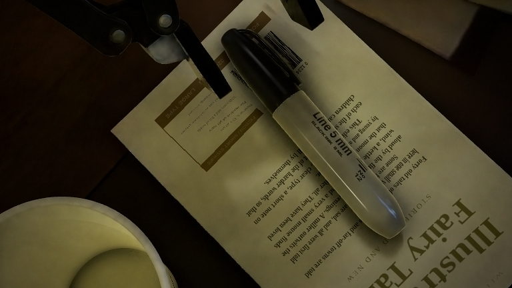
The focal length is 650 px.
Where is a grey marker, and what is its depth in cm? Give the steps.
Position in the image: (360, 197)
Opposite edges: (285, 100), (398, 233)
Apparent size = sqrt((398 - 285)**2 + (233 - 100)**2) = 175 px
Physical size ~ 8.4 cm
Distance = focal length * physical size / apparent size = 650 * 8.4 / 175 = 31.2 cm
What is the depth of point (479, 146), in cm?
35.8
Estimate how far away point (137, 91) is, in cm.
37.7
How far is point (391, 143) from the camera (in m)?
0.33
